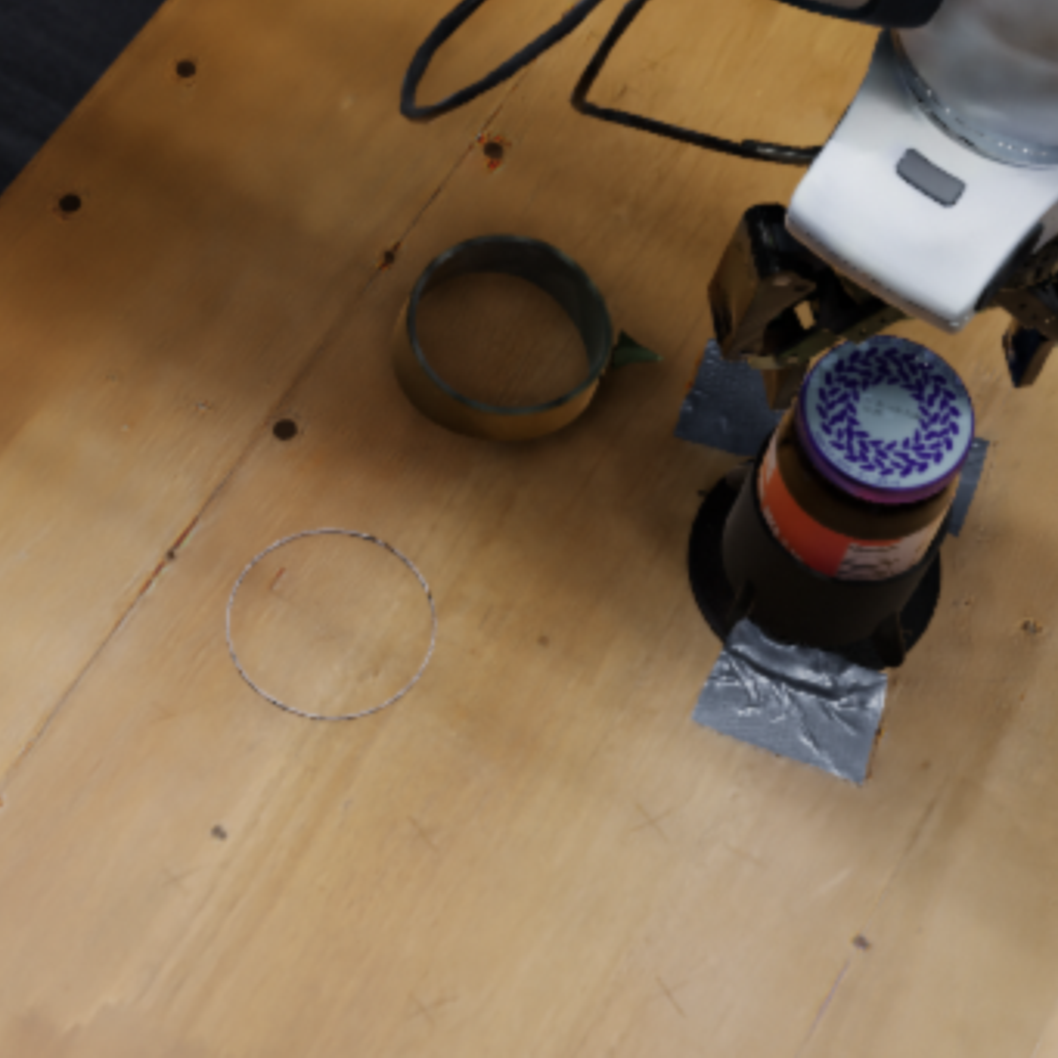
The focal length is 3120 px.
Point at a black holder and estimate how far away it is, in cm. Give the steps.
Pixel: (783, 631)
Edges: (692, 526), (933, 616)
Size in the image = √((933 − 692)² + (616 − 526)²) = 257 px
Real size ≈ 10.3 cm
Distance = focal length × real size ÷ size in the image = 3120 × 10.3 ÷ 257 = 125.0 cm
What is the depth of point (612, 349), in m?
1.286
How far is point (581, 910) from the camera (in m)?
1.166
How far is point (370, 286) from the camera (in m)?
1.274
